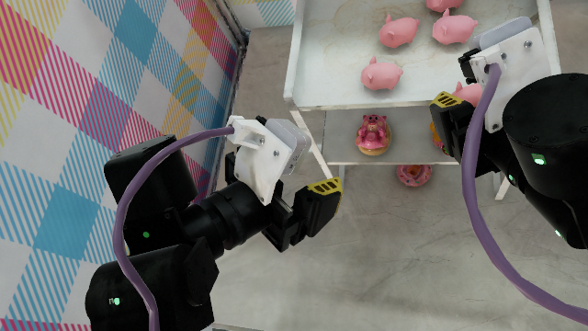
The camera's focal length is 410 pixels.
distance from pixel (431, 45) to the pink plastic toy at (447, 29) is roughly three centimetres
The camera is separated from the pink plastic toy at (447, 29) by forty-six centimetres.
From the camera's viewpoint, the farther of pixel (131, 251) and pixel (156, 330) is pixel (131, 251).
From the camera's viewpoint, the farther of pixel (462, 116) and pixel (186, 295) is pixel (462, 116).
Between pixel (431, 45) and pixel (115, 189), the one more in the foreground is pixel (115, 189).
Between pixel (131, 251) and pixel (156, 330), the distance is ten centimetres.
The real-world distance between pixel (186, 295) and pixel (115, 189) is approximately ten centimetres.
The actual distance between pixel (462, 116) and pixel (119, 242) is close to twenty-nine centimetres.
